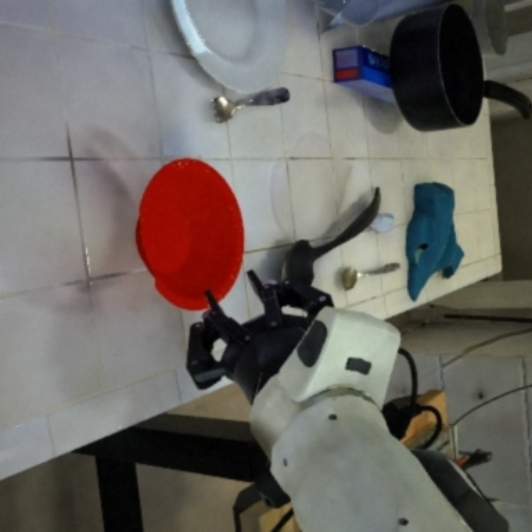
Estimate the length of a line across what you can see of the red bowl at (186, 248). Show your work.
True size ≈ 14.9 cm
Edge pixels: (189, 157), (189, 309)
Size in the image = 309 − 157 = 152 px
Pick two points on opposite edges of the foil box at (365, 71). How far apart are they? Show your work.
True size ≈ 6.9 cm
Edge pixels: (359, 91), (373, 48)
Size in the image = √((373 − 359)² + (91 − 48)²) = 45 px
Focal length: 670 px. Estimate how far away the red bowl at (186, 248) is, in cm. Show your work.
Depth = focal length × true size / size in the image = 670 × 14.9 / 152 = 65.7 cm
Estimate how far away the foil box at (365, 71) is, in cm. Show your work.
Depth = focal length × true size / size in the image = 670 × 6.9 / 45 = 102.7 cm
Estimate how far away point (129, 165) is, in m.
0.664
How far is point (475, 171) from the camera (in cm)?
143.3
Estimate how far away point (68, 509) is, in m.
1.650
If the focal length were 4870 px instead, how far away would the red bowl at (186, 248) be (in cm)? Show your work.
Depth = focal length × true size / size in the image = 4870 × 14.9 / 152 = 477.4 cm
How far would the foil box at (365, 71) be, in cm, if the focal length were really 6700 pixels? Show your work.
Depth = focal length × true size / size in the image = 6700 × 6.9 / 45 = 1027.3 cm
